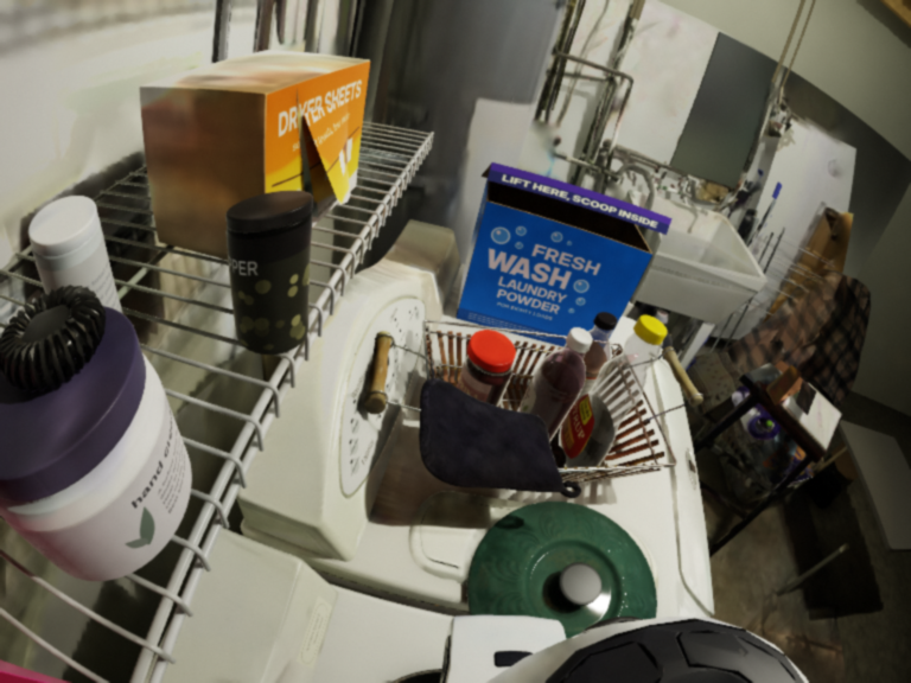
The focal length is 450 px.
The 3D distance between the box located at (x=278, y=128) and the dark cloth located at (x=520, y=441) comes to 40.1 centimeters.
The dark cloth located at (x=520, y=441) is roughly 16.7 centimeters across.
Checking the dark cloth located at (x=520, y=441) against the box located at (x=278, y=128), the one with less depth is the box.
